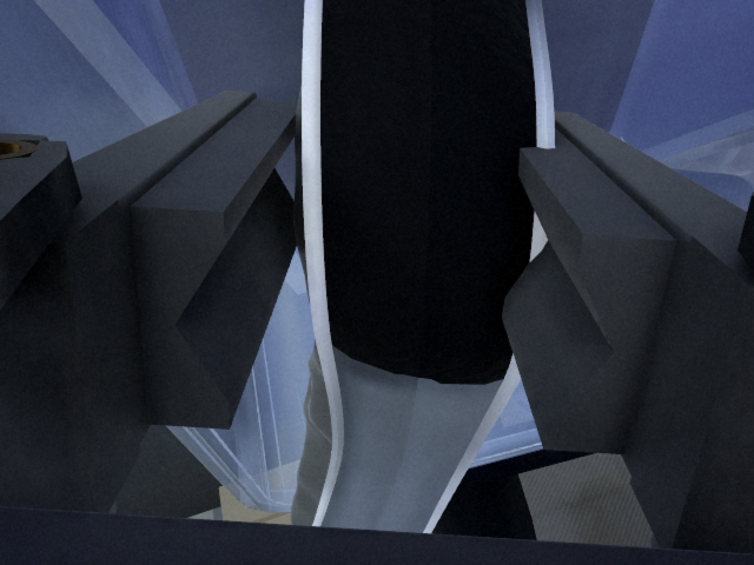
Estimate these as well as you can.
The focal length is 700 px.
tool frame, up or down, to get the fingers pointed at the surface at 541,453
Go down.
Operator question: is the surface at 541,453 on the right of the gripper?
yes
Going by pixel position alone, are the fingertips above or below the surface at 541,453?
The fingertips appear above the surface at 541,453 in the image.
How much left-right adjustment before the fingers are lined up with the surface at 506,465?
Maybe 68 millimeters right.
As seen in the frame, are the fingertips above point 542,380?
Yes.
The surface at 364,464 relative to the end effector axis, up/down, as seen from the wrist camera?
Just 62 millimeters down.
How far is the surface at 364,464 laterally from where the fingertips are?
Approximately 5 millimeters left.
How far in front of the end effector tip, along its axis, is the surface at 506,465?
Approx. 231 millimeters.
